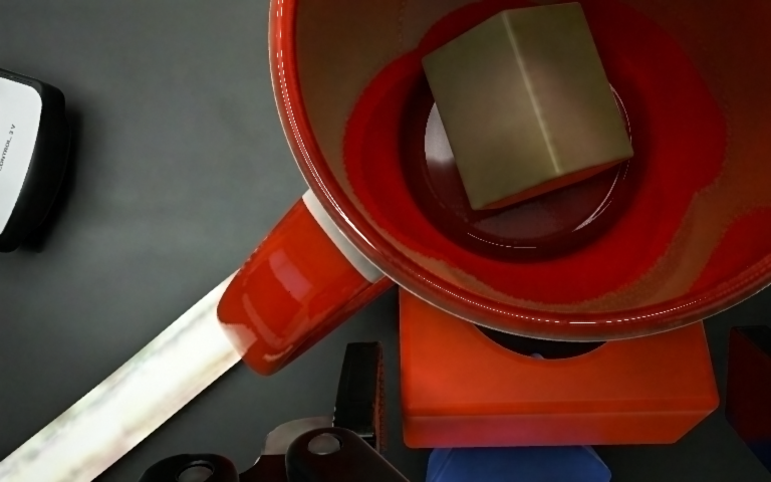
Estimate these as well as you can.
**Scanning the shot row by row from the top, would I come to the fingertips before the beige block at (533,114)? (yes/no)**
no

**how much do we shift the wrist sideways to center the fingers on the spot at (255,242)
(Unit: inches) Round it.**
left: 3 in

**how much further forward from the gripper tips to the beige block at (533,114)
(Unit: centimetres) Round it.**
2 cm

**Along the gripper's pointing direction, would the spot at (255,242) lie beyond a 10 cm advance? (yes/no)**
no

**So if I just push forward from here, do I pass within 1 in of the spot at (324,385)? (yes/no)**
no

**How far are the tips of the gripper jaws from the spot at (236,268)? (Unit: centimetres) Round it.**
10 cm

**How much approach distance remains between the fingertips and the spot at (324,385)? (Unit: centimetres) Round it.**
5 cm

